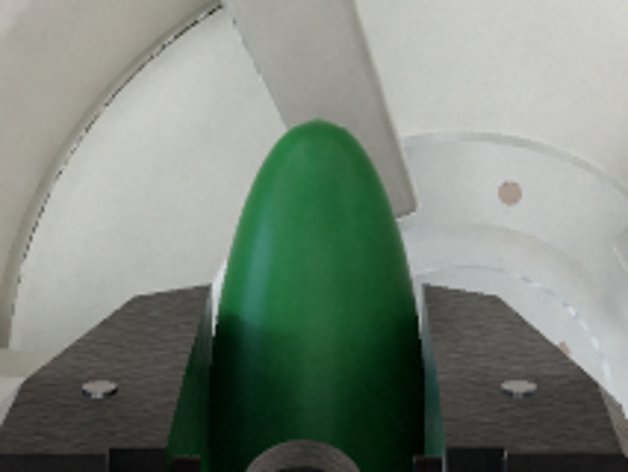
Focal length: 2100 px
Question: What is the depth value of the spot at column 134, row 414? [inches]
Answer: 6.0 inches.

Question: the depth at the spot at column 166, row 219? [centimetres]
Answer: 23.6 centimetres.

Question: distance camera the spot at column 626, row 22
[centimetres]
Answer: 23.2 centimetres.

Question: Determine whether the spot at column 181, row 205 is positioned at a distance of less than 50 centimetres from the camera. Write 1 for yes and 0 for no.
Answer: 1

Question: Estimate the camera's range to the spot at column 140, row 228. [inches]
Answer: 9.3 inches.

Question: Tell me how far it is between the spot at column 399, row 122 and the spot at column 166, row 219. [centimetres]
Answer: 2.8 centimetres.

